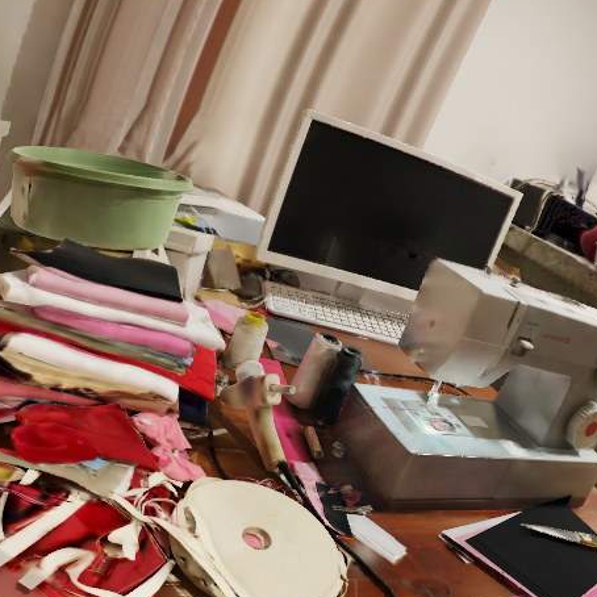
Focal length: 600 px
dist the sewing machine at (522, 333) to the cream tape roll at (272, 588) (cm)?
42.7

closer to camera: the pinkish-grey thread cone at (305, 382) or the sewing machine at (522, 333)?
sewing machine

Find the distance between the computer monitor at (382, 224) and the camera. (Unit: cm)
126.0

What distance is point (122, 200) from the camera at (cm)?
81.3

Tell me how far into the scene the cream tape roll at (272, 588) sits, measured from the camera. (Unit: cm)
49.2

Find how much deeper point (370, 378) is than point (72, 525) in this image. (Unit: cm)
58.5

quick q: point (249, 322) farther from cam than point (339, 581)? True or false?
True

